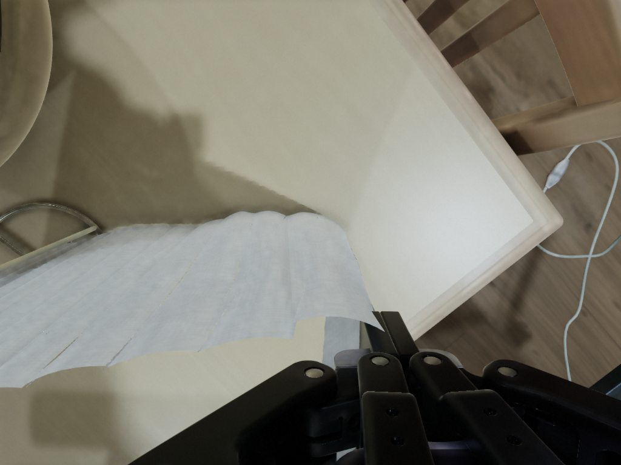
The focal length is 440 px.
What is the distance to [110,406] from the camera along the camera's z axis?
442 millimetres

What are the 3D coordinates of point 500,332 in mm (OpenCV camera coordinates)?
(550, 289, 1280)

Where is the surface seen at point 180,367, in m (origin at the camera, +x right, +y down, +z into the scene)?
(-0.129, 0.134, 0.437)

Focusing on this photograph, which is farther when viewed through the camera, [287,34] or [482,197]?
[482,197]

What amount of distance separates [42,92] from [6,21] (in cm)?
6.0

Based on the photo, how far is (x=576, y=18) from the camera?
312 mm

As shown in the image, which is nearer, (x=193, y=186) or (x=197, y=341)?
(x=197, y=341)

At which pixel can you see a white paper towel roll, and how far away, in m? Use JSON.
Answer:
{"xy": [28, 303], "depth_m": 0.227}

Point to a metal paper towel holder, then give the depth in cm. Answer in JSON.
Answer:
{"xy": [86, 220], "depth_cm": 40.1}

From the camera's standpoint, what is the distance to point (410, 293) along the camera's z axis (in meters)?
0.430

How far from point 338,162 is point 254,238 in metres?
0.145

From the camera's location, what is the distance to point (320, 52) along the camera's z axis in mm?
385

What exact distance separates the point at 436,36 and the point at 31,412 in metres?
1.132

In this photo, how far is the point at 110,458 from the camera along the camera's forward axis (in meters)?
0.453

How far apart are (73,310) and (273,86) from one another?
0.259 meters

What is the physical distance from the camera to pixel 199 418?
1.469 ft

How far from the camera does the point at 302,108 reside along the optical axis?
394 mm

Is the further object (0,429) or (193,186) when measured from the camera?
(0,429)

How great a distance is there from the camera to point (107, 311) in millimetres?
197
